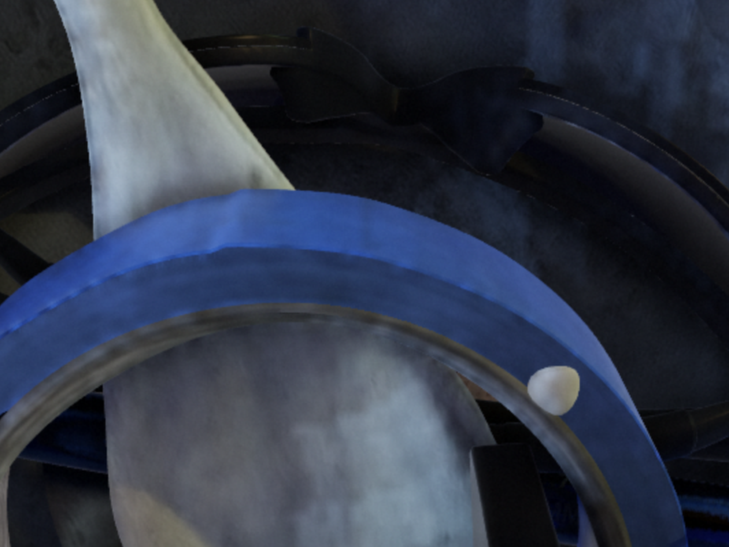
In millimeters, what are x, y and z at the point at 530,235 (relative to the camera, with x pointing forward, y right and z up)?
(231, 27, 6)

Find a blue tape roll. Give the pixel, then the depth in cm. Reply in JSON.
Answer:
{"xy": [448, 306], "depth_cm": 15.0}

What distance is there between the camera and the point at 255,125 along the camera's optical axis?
21.6 centimetres

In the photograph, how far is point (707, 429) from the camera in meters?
0.19

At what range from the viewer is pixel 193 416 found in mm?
181

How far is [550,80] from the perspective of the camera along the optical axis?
22.4cm

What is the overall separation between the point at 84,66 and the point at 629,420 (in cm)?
7.5

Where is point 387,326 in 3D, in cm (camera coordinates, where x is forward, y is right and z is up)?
(15.0, 0.2, -0.6)

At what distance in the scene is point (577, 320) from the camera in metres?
0.17

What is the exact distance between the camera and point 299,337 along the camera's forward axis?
0.584ft

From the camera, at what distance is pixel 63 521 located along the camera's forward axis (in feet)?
0.70

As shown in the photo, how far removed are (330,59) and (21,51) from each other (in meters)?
0.05

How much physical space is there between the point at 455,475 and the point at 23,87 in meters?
0.09

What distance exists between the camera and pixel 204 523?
18.6cm

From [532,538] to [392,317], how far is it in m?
0.03
